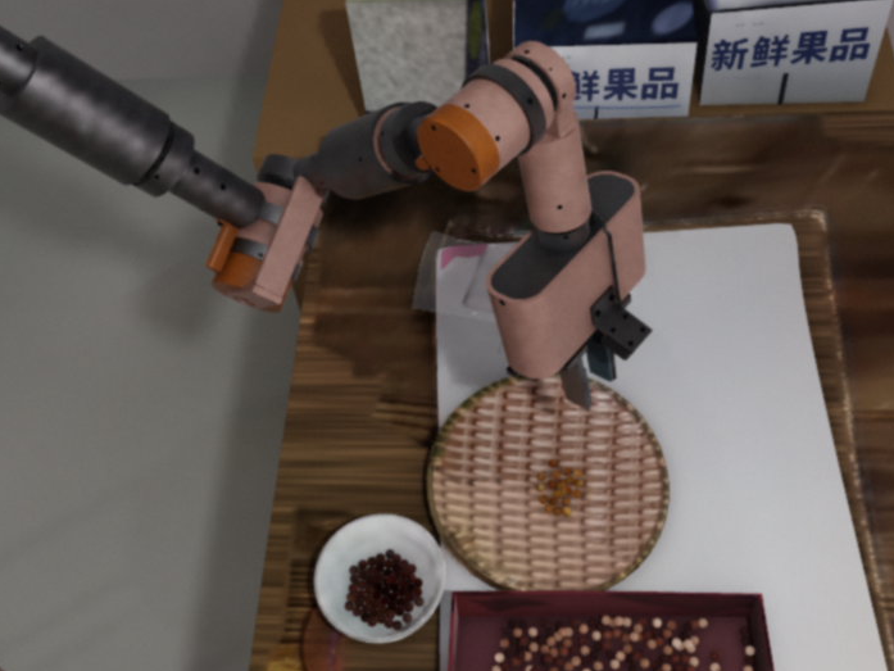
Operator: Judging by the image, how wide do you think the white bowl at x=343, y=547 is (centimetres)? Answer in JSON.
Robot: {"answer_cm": 11.1}
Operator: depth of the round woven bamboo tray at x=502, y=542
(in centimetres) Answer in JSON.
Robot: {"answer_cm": 102.9}
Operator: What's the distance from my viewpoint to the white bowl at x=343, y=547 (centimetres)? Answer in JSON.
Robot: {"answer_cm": 102.3}
